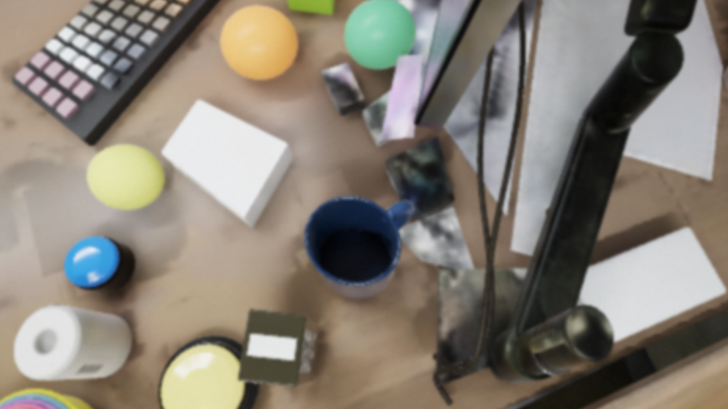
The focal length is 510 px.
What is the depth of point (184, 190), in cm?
53.5
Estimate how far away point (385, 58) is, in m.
0.549
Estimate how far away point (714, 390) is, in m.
0.464
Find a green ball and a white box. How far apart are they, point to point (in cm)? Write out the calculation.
Green ball: pixel (388, 39), depth ≈ 53.4 cm
White box: pixel (243, 188), depth ≈ 50.0 cm
Offset in the image plane ≈ 20.9 cm
Depth offset = 53.4 - 50.0 = 3.4 cm
Straight-line distance = √(offset in the image plane² + depth offset²) = √(20.9² + 3.4²) = 21.2 cm
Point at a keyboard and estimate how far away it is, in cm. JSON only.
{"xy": [105, 69], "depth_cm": 54.9}
